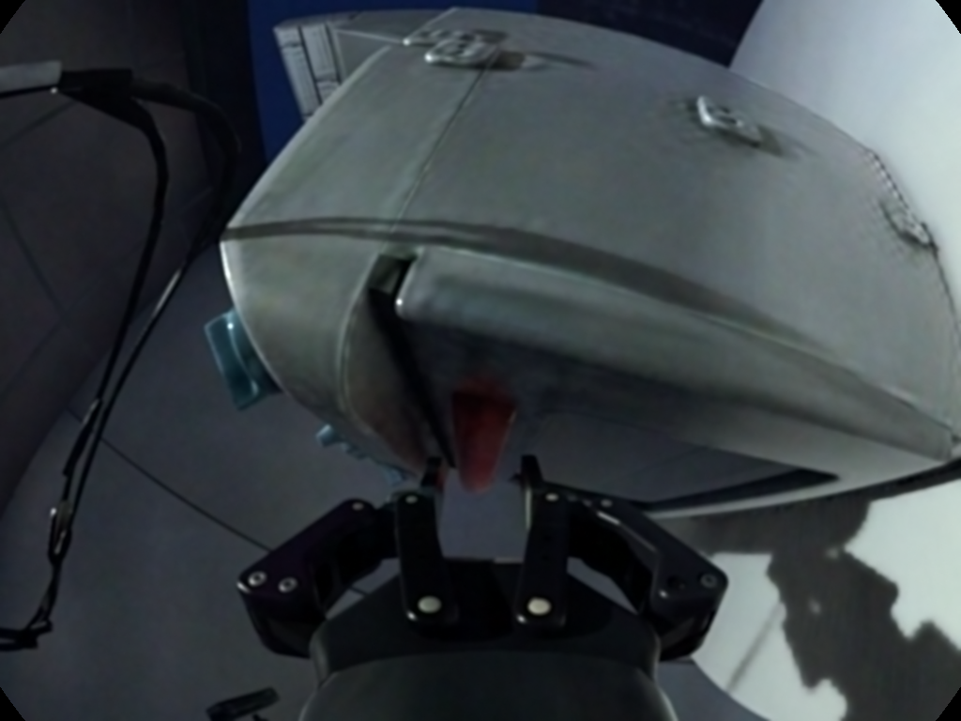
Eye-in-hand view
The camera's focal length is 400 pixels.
How far should I advance the hand so its fingertips are level with pixel (477, 478)?
A. 1.1 inches B. 4.5 inches C. 2.2 inches D. 0.6 inches
A. 1.1 inches
Distance of pixel (311, 76) from the lens?
A. 10.8 inches B. 88.2 inches C. 43.7 inches D. 21.7 inches
A. 10.8 inches
How far to the side of the end effector does pixel (311, 76) lie?
A. left by 6.0 inches B. right by 6.0 inches
A. left by 6.0 inches
how far should the hand go to the side and up or down to be in front of pixel (756, 528)
A. left by 10.0 inches; down by 4.6 inches B. left by 10.0 inches; up by 4.6 inches C. right by 10.0 inches; up by 4.6 inches D. right by 10.0 inches; down by 4.6 inches
D. right by 10.0 inches; down by 4.6 inches
Before approaching pixel (477, 478), how far must I move horizontally and vertically to be lined up?
left by 0.1 inches; down by 0.6 inches
Tell me how far into the scene pixel (756, 528) sits, measured from the camera.
A. 26.6 inches B. 17.2 inches C. 11.2 inches D. 41.0 inches
C. 11.2 inches
